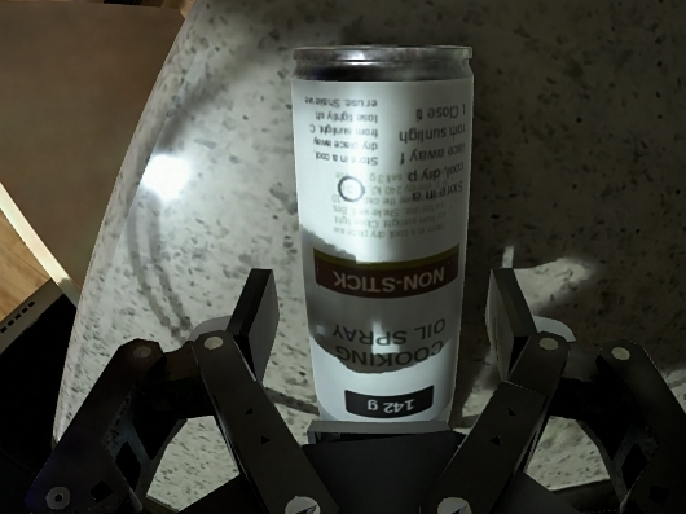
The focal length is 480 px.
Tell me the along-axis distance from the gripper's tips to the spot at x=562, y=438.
0.9 cm.
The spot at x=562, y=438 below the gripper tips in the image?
Yes.
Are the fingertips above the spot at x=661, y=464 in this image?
Yes.
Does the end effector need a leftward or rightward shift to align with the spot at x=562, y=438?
Right.
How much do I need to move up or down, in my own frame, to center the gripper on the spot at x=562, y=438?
Down 11.0 cm.
